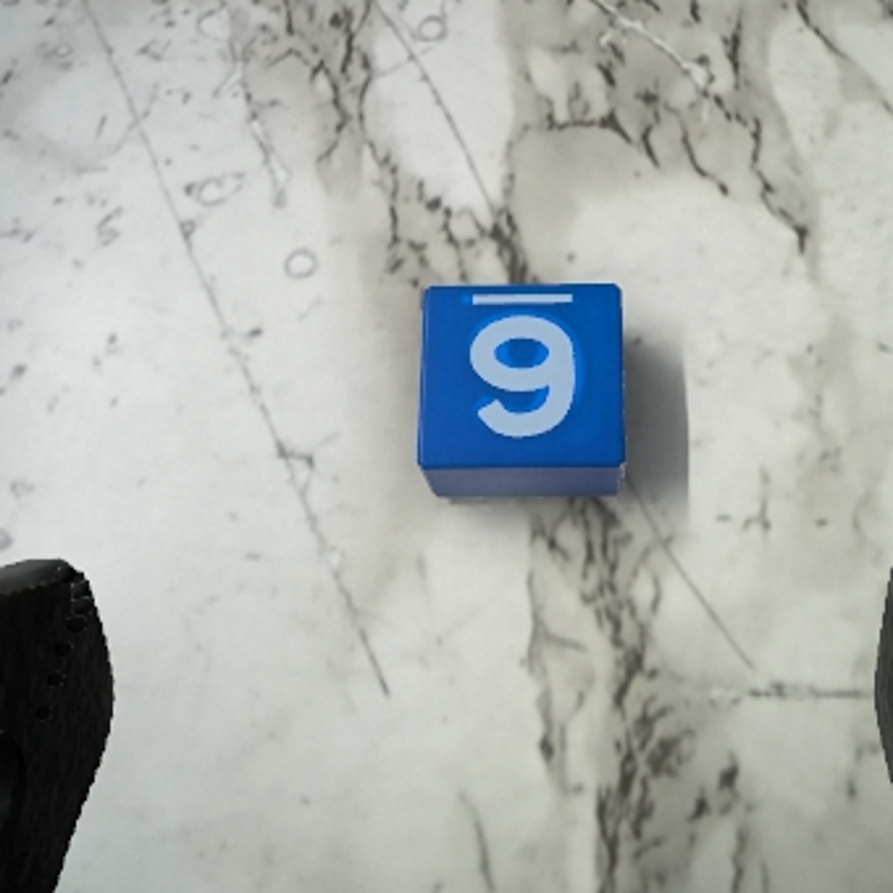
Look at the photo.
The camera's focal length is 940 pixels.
hmm, the point at (x=253, y=179)... left of my hand or right? Format: JSON Answer: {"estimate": "left"}
How far is the dark blue block in front of your fingers, counting only the direction they point? Measure in cm. Format: JSON Answer: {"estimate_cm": 6.5}
The point at (x=668, y=550), left of the hand or right of it? Format: JSON Answer: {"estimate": "right"}
What's the sideways correction so the jaws line up with the dark blue block? Measure in cm. Format: JSON Count right as positive. Answer: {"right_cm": -0.7}
How far must the jaws travel forward to reach the level of the point at (x=668, y=550)? Measure in cm. Format: JSON Answer: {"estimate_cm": 6.7}
Distance and direction, both horizontal and vertical, from the gripper's aim to the point at (x=600, y=263)? Measure in cm. Format: JSON Count right and up as positive. Answer: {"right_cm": 1.0, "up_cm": 0.8}
Say the depth of the point at (x=600, y=263). Measure in cm. Format: JSON Answer: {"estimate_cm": 16.1}
Looking down the gripper's axis, how far ahead of the tips is the point at (x=253, y=179)? Measure in cm. Format: JSON Answer: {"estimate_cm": 11.3}
